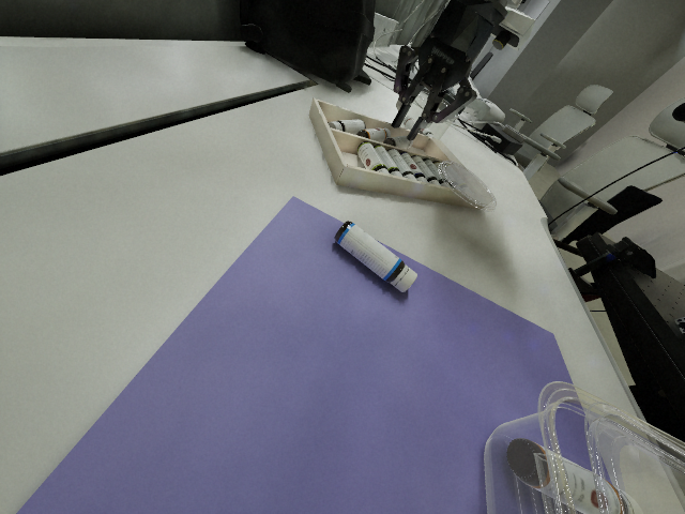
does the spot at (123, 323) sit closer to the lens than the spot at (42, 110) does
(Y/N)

Y

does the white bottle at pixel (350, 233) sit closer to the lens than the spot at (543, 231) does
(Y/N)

Y

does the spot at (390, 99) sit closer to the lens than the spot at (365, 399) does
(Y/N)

N

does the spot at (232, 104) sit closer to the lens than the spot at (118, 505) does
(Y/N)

N

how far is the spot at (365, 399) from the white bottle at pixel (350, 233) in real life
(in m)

0.124 m

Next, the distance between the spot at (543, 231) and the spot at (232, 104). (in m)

0.596 m

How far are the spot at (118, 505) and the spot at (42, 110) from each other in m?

0.281 m

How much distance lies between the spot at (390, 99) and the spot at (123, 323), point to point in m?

0.761 m

